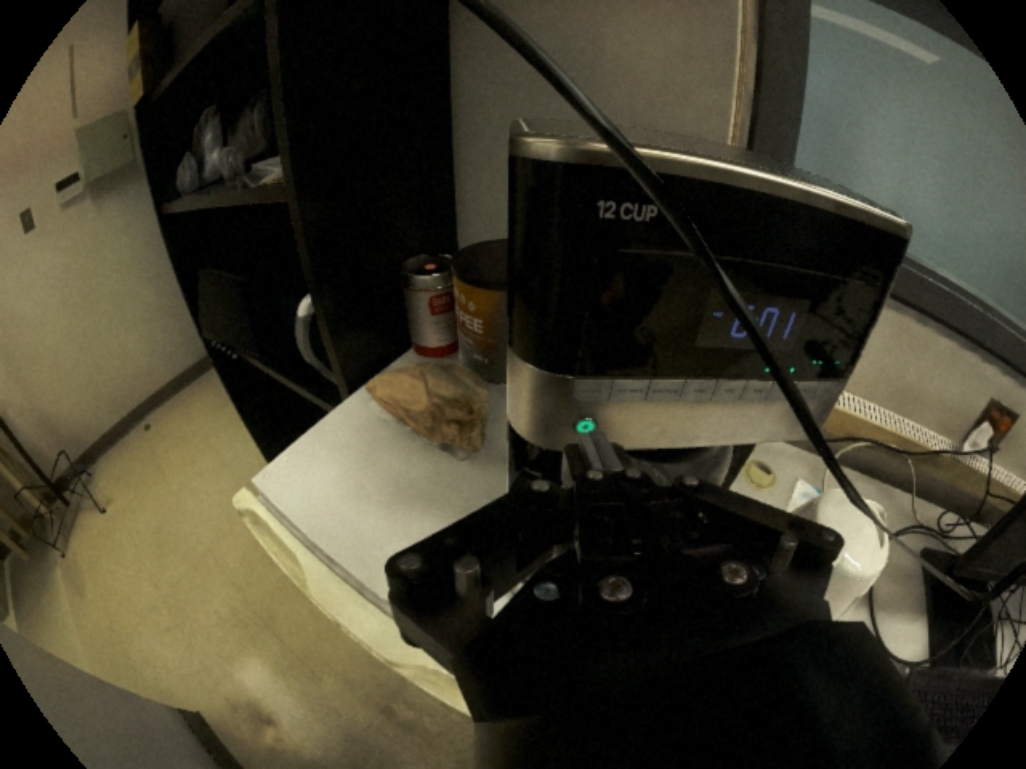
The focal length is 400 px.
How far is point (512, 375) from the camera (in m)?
0.177
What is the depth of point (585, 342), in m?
0.146
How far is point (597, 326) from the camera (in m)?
0.141
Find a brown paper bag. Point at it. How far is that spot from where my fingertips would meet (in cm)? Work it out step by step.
Where the fingertips would meet: at (588, 452), depth ≈ 16.6 cm
Brown paper bag: at (454, 394), depth ≈ 46.2 cm
Forward = object depth − fingertip depth = 46.2 − 16.6 = 29.6 cm
Right of the fingertips ≈ -10.1 cm
Down from the fingertips ≈ -1.7 cm
Total distance = √(forward² + right² + down²) = √(29.6² + (-10.1)² + (-1.7)²) = 31.3 cm
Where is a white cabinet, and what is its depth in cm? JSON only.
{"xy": [303, 555], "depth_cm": 35.8}
